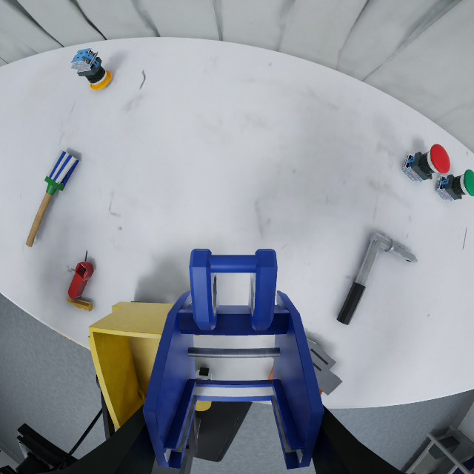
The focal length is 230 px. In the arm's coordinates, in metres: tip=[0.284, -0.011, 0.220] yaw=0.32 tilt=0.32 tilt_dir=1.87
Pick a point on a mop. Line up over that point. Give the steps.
Mop: pixel (62, 173)
Spot straight below the gripper: (234, 299)
Offset right in the image ≈ -0.249 m
Offset up in the image ≈ 0.168 m
Image right, in the arm's axes = (cos(yaw), sin(yaw)) = (cos(0.32), sin(0.32)) = (0.949, 0.315)
Image up, in the arm's axes = (-sin(yaw), cos(yaw)) = (-0.315, 0.949)
Move = offset right * image right + offset up * image up = -0.249 * (0.949, 0.315) + 0.168 * (-0.315, 0.949) = (-0.289, 0.081) m
Goal = tip + move = (0.284, -0.011) + (-0.289, 0.081) = (-0.005, 0.070) m
Distance to move = sqrt((-0.289)^2 + 0.081^2) = 0.300 m
Lined up already (within 0.02 m)? 0.300 >= 0.02, so no
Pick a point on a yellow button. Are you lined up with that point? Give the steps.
Yellow button: pixel (85, 66)
Spot straight below the gripper: (234, 299)
Offset right in the image ≈ -0.213 m
Offset up in the image ≈ 0.319 m
Image right, in the arm's axes = (cos(yaw), sin(yaw)) = (cos(0.32), sin(0.32)) = (0.949, 0.315)
Image up, in the arm's axes = (-sin(yaw), cos(yaw)) = (-0.315, 0.949)
Move = offset right * image right + offset up * image up = -0.213 * (0.949, 0.315) + 0.319 * (-0.315, 0.949) = (-0.303, 0.236) m
Goal = tip + move = (0.284, -0.011) + (-0.303, 0.236) = (-0.019, 0.225) m
Distance to move = sqrt((-0.303)^2 + 0.236^2) = 0.384 m
Lined up (within 0.02 m)? 0.384 >= 0.02, so no
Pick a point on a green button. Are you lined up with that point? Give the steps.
Green button: pixel (454, 192)
Spot straight below the gripper: (234, 299)
Offset right in the image ≈ 0.343 m
Offset up in the image ≈ 0.148 m
Image right, in the arm's axes = (cos(yaw), sin(yaw)) = (cos(0.32), sin(0.32)) = (0.949, 0.315)
Image up, in the arm's axes = (-sin(yaw), cos(yaw)) = (-0.315, 0.949)
Move = offset right * image right + offset up * image up = 0.343 * (0.949, 0.315) + 0.148 * (-0.315, 0.949) = (0.279, 0.248) m
Goal = tip + move = (0.284, -0.011) + (0.279, 0.248) = (0.563, 0.237) m
Distance to move = sqrt(0.279^2 + 0.248^2) = 0.373 m
Lined up (within 0.02 m)? 0.373 >= 0.02, so no
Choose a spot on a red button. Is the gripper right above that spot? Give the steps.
Red button: pixel (435, 160)
Spot straight below the gripper: (234, 299)
Offset right in the image ≈ 0.255 m
Offset up in the image ≈ 0.175 m
Image right, in the arm's axes = (cos(yaw), sin(yaw)) = (cos(0.32), sin(0.32)) = (0.949, 0.315)
Image up, in the arm's axes = (-sin(yaw), cos(yaw)) = (-0.315, 0.949)
Move = offset right * image right + offset up * image up = 0.255 * (0.949, 0.315) + 0.175 * (-0.315, 0.949) = (0.187, 0.246) m
Goal = tip + move = (0.284, -0.011) + (0.187, 0.246) = (0.471, 0.235) m
Distance to move = sqrt(0.187^2 + 0.246^2) = 0.309 m
Lined up (within 0.02 m)? 0.309 >= 0.02, so no
